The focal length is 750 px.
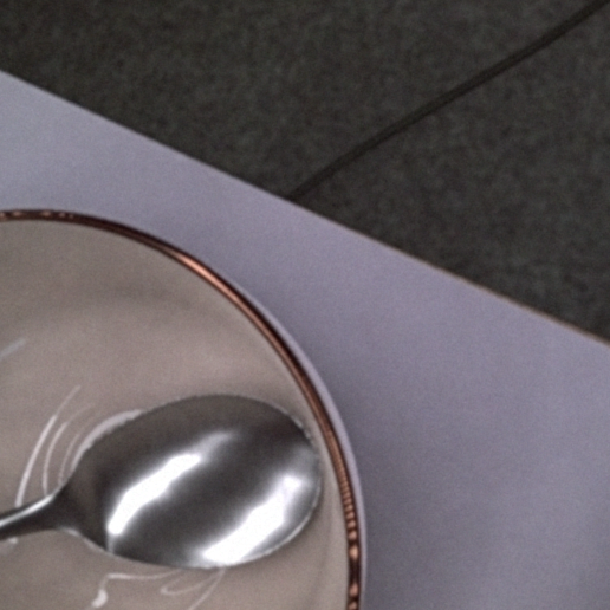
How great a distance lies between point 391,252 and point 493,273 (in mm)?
659

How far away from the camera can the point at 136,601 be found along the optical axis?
173 mm

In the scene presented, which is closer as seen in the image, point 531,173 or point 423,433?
point 423,433

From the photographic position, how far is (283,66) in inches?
34.28

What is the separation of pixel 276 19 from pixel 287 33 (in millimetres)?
23

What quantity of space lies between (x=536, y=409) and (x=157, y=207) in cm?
10.4

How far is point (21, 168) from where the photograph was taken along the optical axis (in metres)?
0.197

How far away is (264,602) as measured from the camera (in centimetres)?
16.0

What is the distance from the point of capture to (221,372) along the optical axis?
166mm

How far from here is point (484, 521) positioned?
17.0 cm

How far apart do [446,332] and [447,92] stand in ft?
2.304

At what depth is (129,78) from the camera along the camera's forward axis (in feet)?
2.967

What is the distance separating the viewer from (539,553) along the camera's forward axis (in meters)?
0.167

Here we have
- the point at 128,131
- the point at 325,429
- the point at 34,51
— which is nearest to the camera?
the point at 325,429

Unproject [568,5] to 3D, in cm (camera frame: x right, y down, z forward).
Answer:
(28.2, -32.1, 81.9)

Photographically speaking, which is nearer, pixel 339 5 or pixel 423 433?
pixel 423 433

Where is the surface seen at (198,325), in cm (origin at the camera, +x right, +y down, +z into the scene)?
(-2.3, 0.5, 16.2)

